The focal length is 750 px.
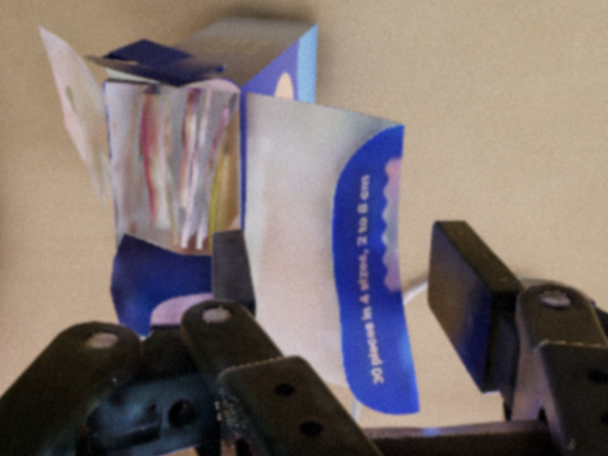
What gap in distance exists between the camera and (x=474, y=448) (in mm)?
97

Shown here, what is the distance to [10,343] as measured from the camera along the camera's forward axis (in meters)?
0.35

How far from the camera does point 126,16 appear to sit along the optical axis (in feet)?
0.90

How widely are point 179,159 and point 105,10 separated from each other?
0.353 ft

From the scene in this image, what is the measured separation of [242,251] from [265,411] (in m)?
0.06

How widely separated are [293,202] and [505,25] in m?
0.12

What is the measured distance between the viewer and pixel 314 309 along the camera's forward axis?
0.18 metres

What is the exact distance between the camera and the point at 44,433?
93 millimetres

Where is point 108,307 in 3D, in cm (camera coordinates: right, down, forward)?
(-8.8, 3.6, 32.8)

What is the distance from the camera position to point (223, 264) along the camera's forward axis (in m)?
0.15

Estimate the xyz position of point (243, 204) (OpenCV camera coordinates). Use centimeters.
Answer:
(-1.5, -0.6, 18.4)

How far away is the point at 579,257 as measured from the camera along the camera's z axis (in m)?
0.28

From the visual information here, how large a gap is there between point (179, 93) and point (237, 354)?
3.95 inches

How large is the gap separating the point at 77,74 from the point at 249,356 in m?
0.11

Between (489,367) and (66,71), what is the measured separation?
5.01 inches

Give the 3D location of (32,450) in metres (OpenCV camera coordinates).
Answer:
(-0.034, 0.028, 0.089)

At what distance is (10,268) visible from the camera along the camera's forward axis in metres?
0.33

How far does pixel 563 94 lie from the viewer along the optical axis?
0.26 m
